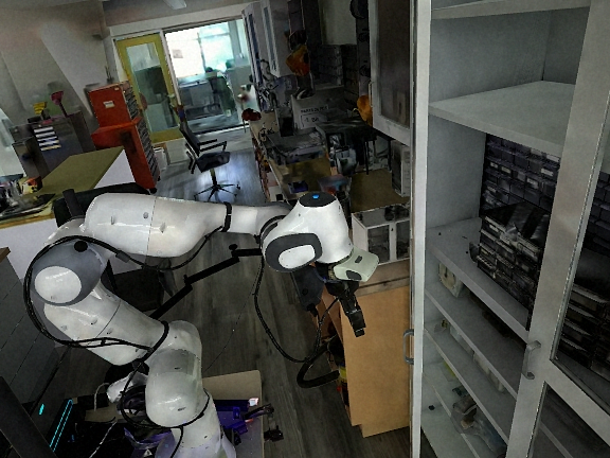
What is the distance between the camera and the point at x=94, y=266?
roughly 61.4 centimetres
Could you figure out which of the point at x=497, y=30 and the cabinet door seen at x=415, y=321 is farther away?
the point at x=497, y=30
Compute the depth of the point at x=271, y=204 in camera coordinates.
roughly 83.9 centimetres
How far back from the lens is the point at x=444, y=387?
roughly 168.3 centimetres
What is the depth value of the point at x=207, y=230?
roughly 77.1 centimetres
